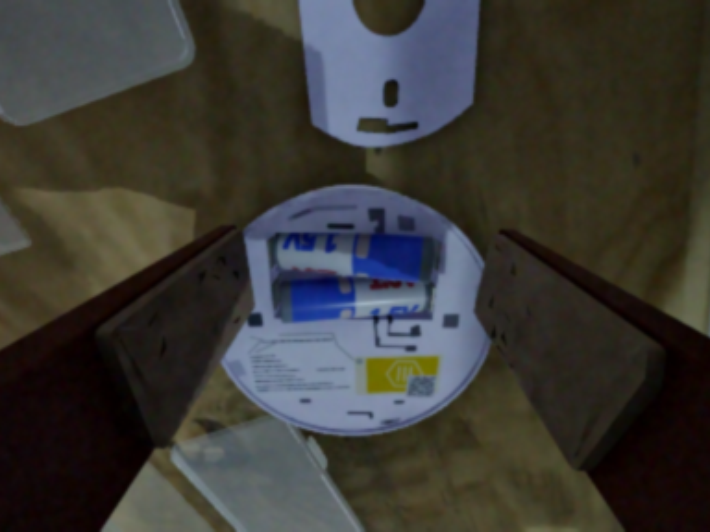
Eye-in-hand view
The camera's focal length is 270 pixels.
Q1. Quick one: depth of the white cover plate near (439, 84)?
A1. I'd say 10.1 centimeters.

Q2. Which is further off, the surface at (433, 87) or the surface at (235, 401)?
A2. The surface at (235, 401), by depth.

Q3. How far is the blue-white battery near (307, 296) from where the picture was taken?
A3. 8.2 centimeters from the camera.

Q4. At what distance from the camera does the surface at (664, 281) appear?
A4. That's 13.4 centimeters.

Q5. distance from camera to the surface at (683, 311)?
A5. Maybe 14.0 centimeters.

